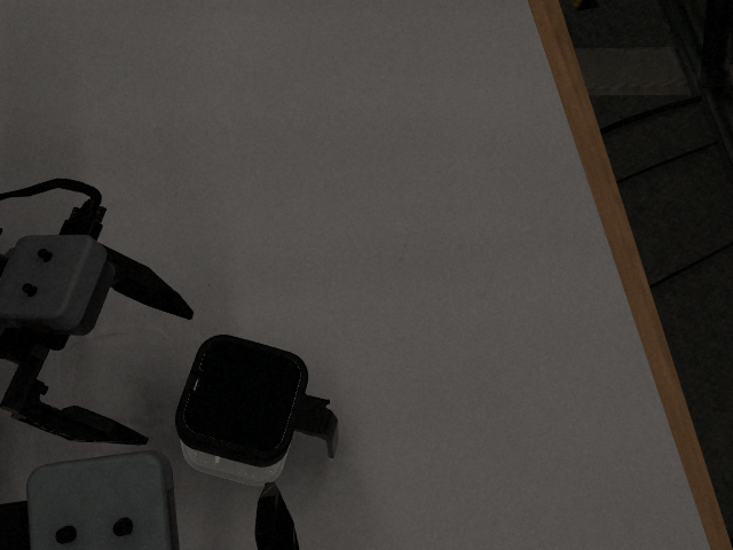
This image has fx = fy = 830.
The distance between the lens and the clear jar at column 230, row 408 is 0.522 metres.
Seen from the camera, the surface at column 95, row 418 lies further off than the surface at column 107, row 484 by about 0.185 metres.
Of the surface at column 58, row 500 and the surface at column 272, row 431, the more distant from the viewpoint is the surface at column 272, row 431.
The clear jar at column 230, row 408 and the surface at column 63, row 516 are 0.232 metres apart.
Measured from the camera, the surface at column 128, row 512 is 0.289 metres away.
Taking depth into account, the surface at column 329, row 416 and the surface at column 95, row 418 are 0.145 metres apart.
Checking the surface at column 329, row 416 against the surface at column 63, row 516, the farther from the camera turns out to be the surface at column 329, row 416.
